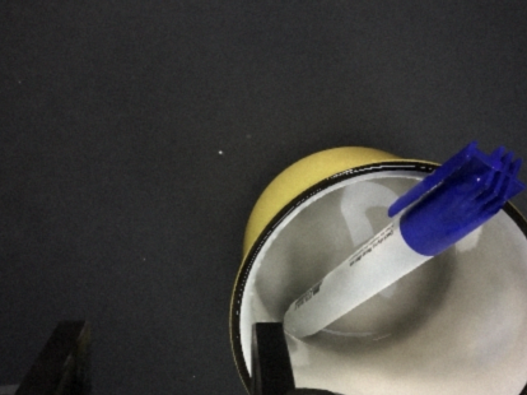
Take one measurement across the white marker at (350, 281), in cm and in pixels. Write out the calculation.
True size ~ 1.4 cm
Opposite edges: (339, 265), (364, 300)
Size in the image = sqrt((364 - 339)**2 + (300 - 265)**2) = 43 px
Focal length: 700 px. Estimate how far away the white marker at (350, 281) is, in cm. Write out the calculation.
Depth = focal length * true size / size in the image = 700 * 1.4 / 43 = 22.8 cm
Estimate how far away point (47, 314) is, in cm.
29.8
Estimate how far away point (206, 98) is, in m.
0.278
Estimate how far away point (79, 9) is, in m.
0.271
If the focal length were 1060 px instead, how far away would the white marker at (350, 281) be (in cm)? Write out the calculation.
Depth = focal length * true size / size in the image = 1060 * 1.4 / 43 = 34.5 cm
